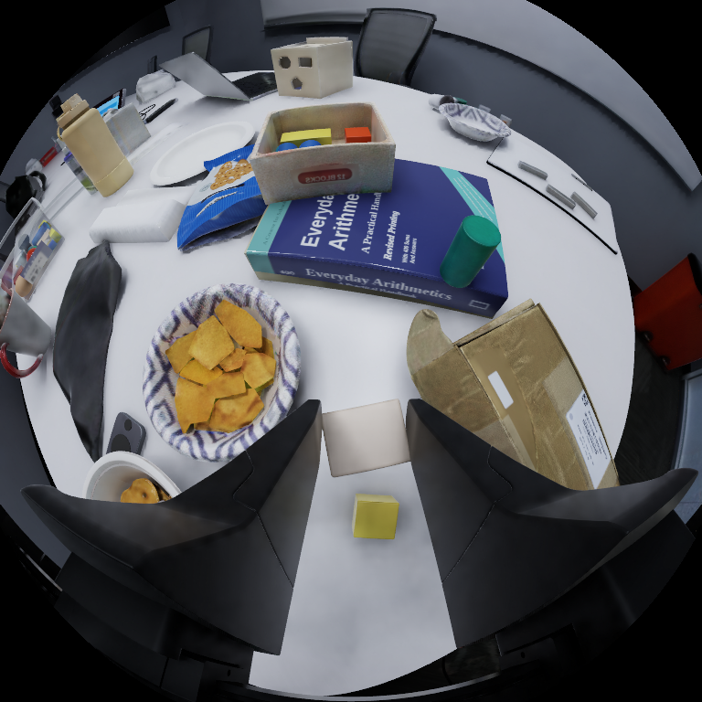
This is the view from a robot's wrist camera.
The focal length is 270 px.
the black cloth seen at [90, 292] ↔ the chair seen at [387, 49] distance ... 162 cm
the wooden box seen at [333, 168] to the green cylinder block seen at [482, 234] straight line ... 15 cm
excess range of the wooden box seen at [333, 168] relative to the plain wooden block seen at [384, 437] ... 13 cm
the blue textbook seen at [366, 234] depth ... 23 cm
